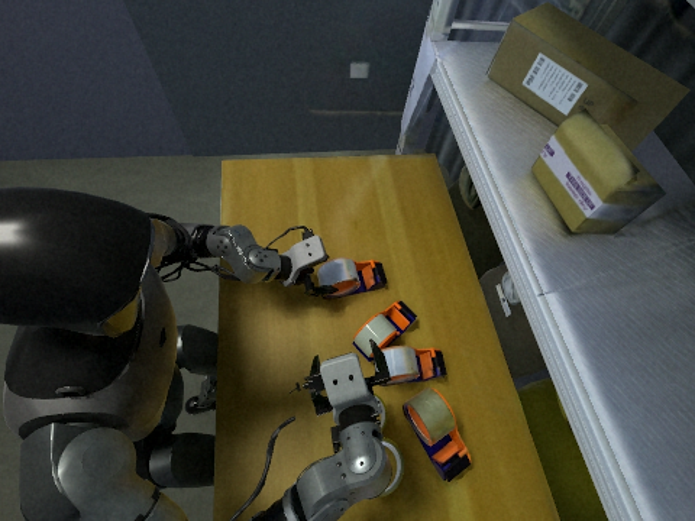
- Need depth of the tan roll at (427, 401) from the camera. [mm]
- roughly 637 mm
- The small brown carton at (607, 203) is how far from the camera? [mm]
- roughly 541 mm
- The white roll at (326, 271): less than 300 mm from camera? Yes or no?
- no
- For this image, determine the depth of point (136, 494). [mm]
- roughly 384 mm
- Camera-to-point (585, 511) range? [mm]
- roughly 744 mm
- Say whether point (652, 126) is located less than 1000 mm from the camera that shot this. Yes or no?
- yes
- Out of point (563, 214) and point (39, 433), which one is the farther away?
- point (563, 214)
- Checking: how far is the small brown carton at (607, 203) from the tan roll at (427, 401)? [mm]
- roughly 456 mm
